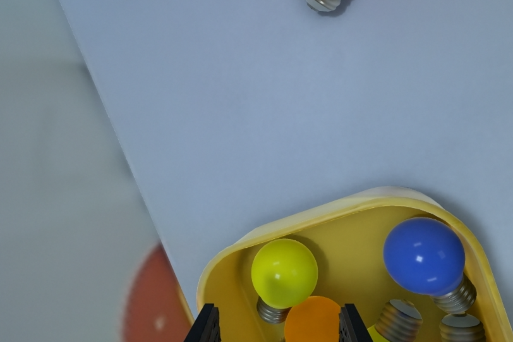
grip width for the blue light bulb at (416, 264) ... 3.9cm
